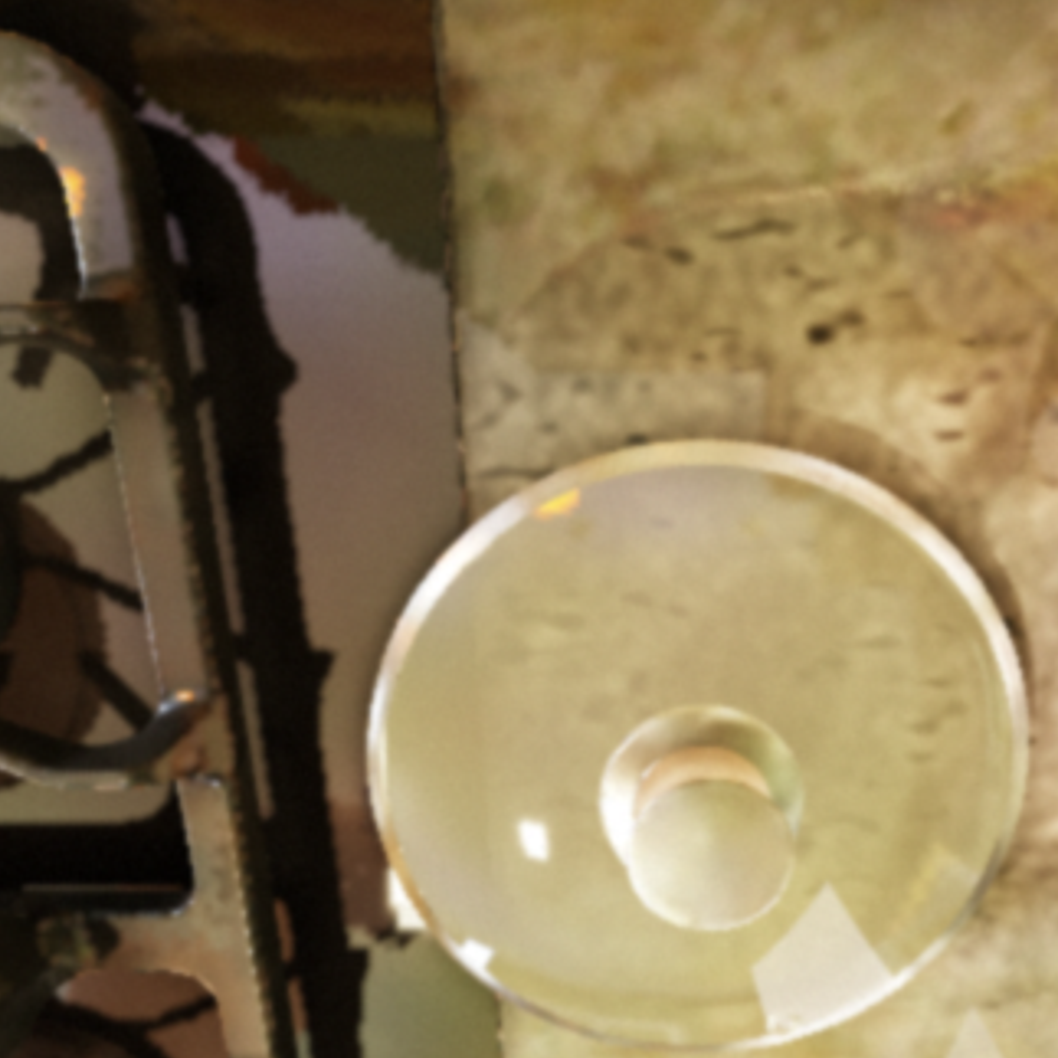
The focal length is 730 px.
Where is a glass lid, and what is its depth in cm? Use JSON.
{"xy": [627, 633], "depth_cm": 19.1}
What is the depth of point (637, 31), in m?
0.182
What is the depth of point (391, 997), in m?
0.249
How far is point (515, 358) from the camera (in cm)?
20.1
